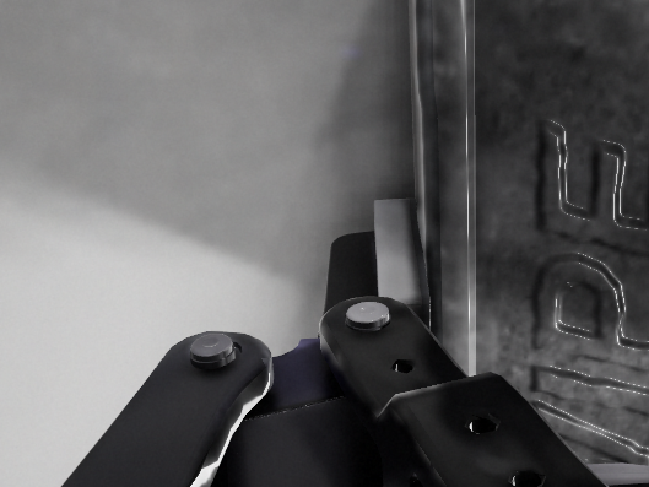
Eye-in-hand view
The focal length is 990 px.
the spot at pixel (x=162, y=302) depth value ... 6.7 inches
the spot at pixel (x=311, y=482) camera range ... 4.6 inches
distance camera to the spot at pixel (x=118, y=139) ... 6.2 inches
